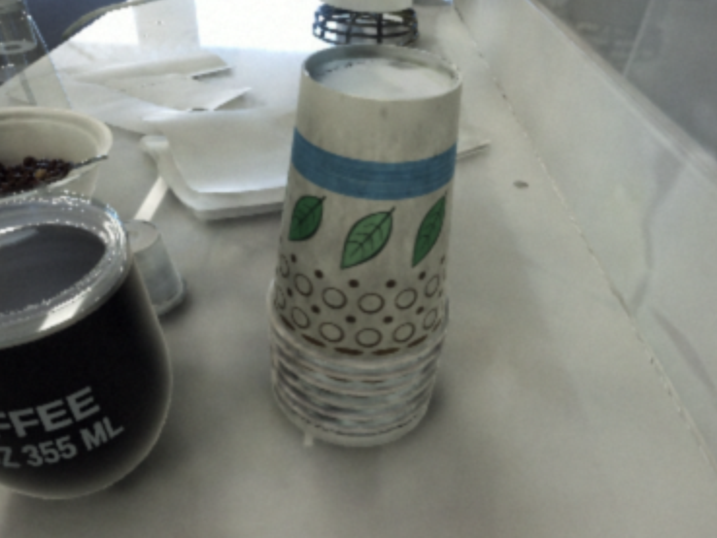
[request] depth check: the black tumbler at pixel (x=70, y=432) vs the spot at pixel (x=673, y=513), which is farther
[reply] the spot at pixel (x=673, y=513)
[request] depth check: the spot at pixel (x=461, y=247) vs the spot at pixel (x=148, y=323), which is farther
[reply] the spot at pixel (x=461, y=247)
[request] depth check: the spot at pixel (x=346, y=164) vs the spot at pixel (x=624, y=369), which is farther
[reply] the spot at pixel (x=624, y=369)
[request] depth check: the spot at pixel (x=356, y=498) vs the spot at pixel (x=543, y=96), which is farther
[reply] the spot at pixel (x=543, y=96)
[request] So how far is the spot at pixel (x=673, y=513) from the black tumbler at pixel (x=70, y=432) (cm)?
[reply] around 26.4 cm
